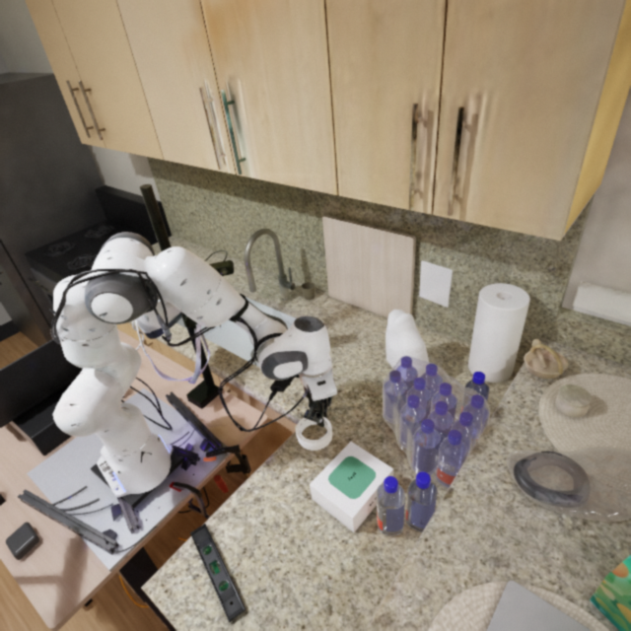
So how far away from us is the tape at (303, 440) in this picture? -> 1.160 meters.
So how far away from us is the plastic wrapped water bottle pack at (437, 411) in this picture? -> 1.063 meters.
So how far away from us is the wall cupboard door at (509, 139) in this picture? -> 0.832 meters.
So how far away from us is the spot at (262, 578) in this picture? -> 0.963 meters.
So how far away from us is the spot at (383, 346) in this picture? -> 1.548 meters.
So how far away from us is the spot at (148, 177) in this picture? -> 2.410 meters.
